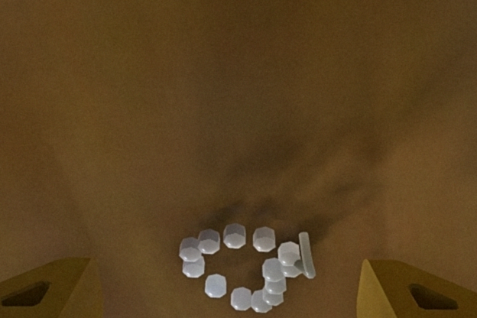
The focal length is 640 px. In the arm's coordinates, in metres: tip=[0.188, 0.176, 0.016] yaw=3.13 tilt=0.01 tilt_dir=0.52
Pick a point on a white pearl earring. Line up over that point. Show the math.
White pearl earring: pixel (260, 298)
Spot straight below the gripper: (228, 200)
Offset right in the image ≈ 0.006 m
Offset up in the image ≈ -0.020 m
Image right, in the arm's axes = (cos(yaw), sin(yaw)) = (cos(3.13), sin(3.13)) = (-1.000, 0.012)
Image up, in the arm's axes = (-sin(yaw), cos(yaw)) = (-0.012, -1.000)
Move = offset right × image right + offset up × image up = 0.006 × (-1.000, 0.012) + (-0.020) × (-0.012, -1.000) = (-0.006, 0.020) m
New position = tip + move = (0.188, 0.176) + (-0.006, 0.020) = (0.182, 0.196) m
Length of the move = √((-0.006)² + 0.020²) = 0.021 m
Lined up before moving (within 0.02 m)? 0.021 ≥ 0.02, so no
